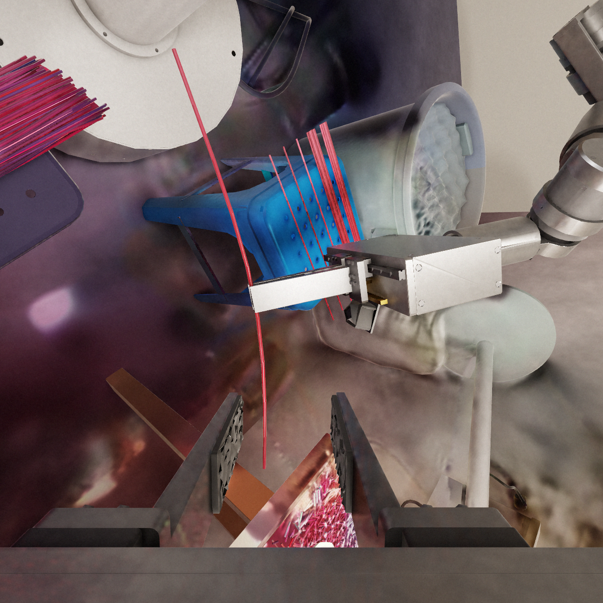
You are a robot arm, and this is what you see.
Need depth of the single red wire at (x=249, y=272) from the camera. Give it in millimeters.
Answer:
303 mm
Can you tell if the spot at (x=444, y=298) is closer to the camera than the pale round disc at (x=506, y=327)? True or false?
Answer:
True
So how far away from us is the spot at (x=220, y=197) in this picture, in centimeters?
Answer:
78.0 cm
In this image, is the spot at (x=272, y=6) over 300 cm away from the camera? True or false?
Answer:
False
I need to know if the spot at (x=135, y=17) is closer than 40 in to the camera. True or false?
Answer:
True
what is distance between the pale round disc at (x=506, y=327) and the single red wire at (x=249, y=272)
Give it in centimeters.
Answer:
104.7 cm
